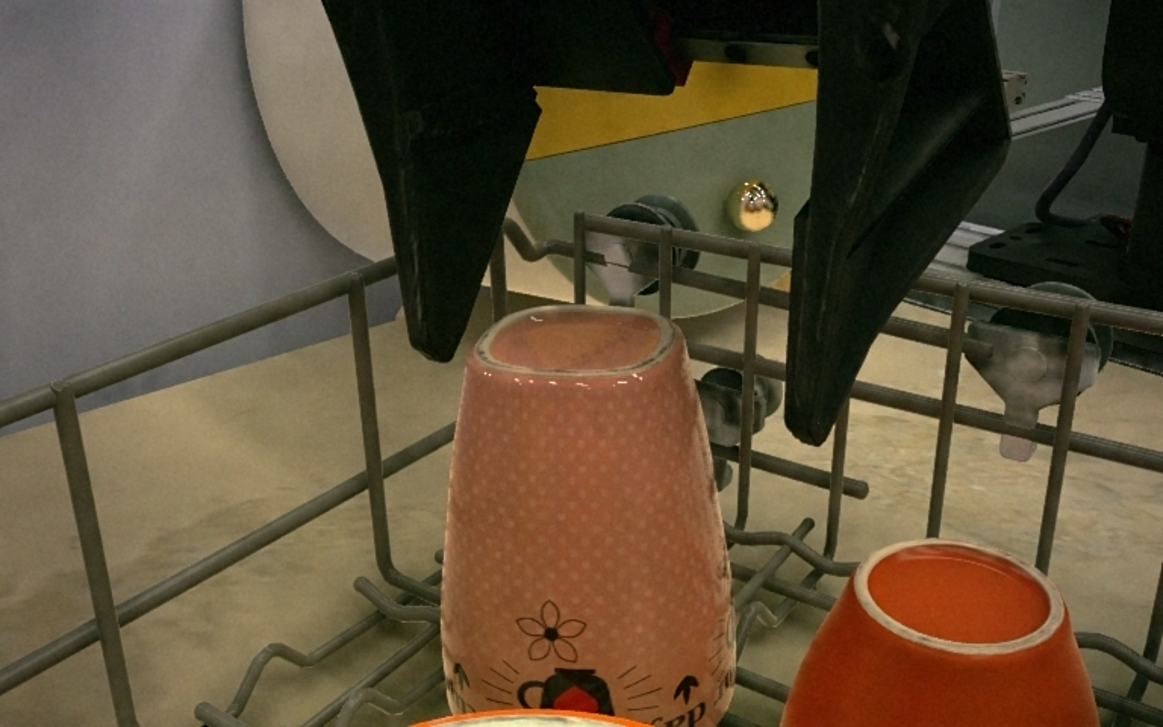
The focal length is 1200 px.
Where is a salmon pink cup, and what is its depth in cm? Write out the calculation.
Pixel: (629, 533)
Edges: (447, 515), (720, 515)
Size in the image = 720 - 447 = 273 px
Physical size ≈ 5.9 cm
Distance from the camera = focal length × physical size / size in the image = 1200 × 5.9 / 273 = 25.9 cm
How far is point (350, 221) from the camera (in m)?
0.540
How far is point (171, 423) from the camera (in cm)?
45.6
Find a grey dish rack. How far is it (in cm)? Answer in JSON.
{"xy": [1027, 349], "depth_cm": 29.7}
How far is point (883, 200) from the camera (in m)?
0.237
